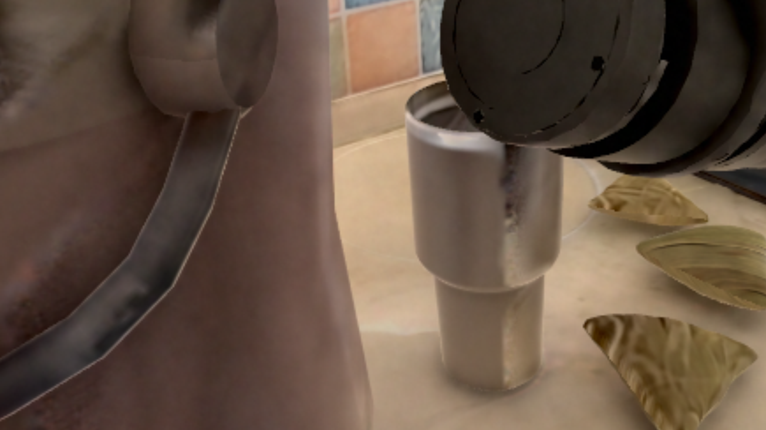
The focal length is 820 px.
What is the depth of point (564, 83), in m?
0.20
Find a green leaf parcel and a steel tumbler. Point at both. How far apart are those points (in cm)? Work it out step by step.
Green leaf parcel: at (684, 252), depth: about 62.3 cm
Steel tumbler: at (486, 316), depth: about 51.8 cm
Gap across the image: about 16.0 cm
Depth gap = 62.3 - 51.8 = 10.5 cm
Straight-line distance = sqrt(gap across the image^2 + depth gap^2) = sqrt(16.0^2 + 10.5^2) = 19.1 cm
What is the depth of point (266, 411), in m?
0.27
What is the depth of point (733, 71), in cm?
22.5
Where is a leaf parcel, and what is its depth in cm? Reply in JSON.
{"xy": [671, 376], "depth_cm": 50.1}
